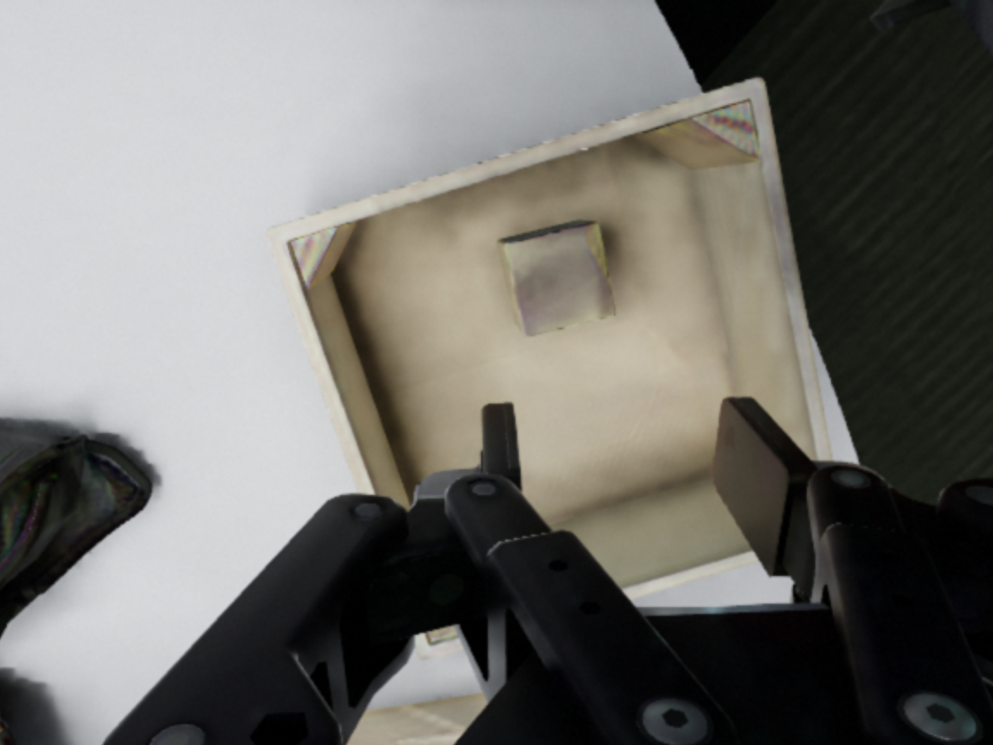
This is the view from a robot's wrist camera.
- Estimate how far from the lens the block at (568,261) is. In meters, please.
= 0.232
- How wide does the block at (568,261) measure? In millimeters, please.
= 31
